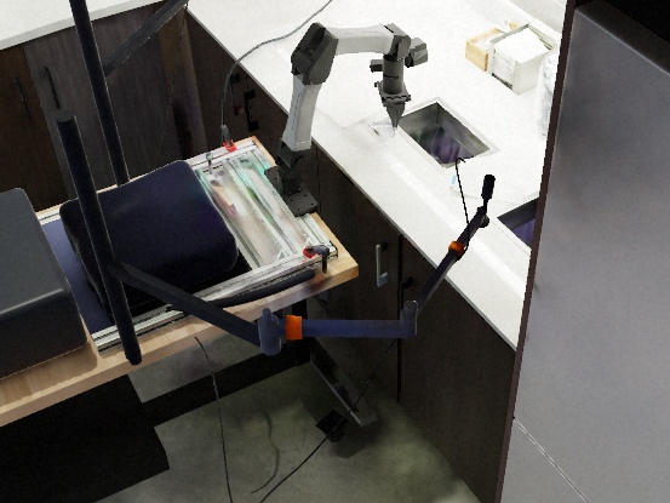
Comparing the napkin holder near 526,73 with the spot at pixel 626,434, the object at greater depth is the napkin holder near 526,73.
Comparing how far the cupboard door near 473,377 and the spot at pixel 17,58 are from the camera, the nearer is the cupboard door near 473,377.
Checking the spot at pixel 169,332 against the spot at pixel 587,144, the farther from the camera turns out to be the spot at pixel 169,332.
